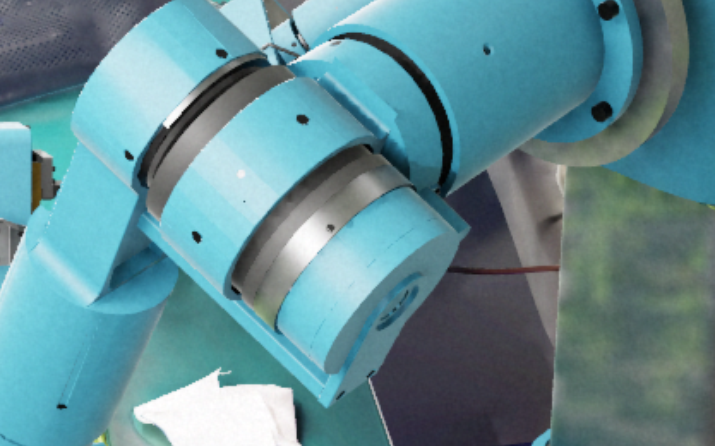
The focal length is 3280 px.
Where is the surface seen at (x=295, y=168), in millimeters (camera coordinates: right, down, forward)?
(-29, -25, 1545)

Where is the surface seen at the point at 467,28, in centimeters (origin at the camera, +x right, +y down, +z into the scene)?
(5.5, -9.7, 163.7)

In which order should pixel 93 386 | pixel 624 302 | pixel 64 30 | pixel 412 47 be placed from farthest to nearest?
1. pixel 64 30
2. pixel 624 302
3. pixel 93 386
4. pixel 412 47

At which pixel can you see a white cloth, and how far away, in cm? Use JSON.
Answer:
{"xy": [192, 427], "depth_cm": 220.8}

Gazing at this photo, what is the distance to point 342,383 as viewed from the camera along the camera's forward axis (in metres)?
1.597

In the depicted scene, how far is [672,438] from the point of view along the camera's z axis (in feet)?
6.495

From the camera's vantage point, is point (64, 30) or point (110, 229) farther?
point (64, 30)

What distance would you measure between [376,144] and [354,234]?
0.073 metres

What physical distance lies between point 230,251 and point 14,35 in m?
1.018

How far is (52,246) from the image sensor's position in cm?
168.5

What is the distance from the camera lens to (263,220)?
5.071ft

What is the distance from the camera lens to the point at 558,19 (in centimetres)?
167.1

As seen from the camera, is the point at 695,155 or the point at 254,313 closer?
the point at 254,313

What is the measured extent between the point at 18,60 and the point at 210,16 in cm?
95.1

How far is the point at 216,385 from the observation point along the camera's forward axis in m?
2.237

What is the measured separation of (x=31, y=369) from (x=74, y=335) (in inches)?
1.63

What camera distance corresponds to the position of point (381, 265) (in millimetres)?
1535

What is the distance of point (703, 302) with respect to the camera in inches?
75.23
